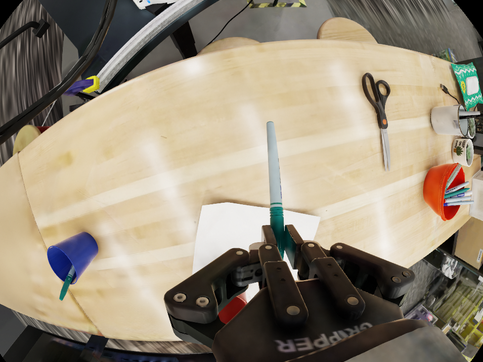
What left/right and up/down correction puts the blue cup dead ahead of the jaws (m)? left: 0.328, then down: 0.086
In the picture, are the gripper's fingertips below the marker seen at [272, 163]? yes
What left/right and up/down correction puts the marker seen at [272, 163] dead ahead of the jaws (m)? left: 0.002, then up: 0.056
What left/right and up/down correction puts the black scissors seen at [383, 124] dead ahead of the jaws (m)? right: 0.245, then up: 0.129
